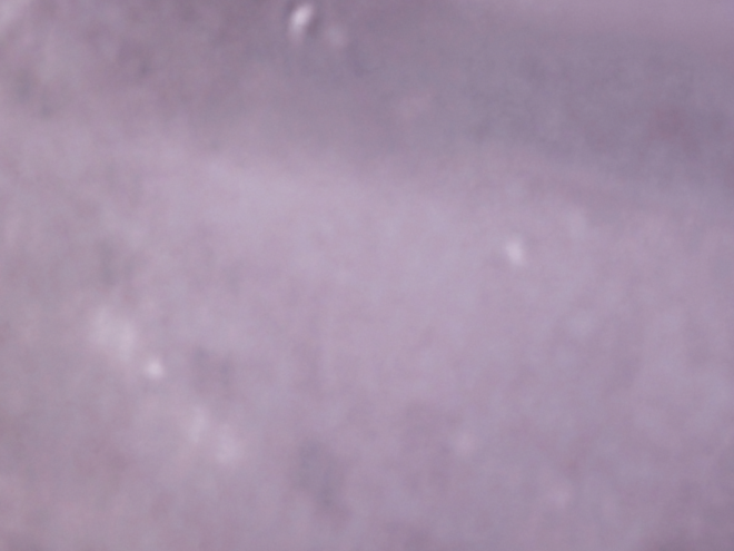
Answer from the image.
**Question:** How far is the spot at pixel (340,305) from where the picture was taken?
**Answer:** 0.137 metres

**Question:** Tell me how far into the scene the spot at pixel (249,491) sits, measured from the camera.
**Answer:** 0.137 metres

**Question:** How far is the spot at pixel (616,393) from me, looking through this camera?
**Answer:** 0.138 metres

**Question:** Tell me how far into the scene the spot at pixel (81,527) sits, measured from the camera.
**Answer:** 0.137 metres

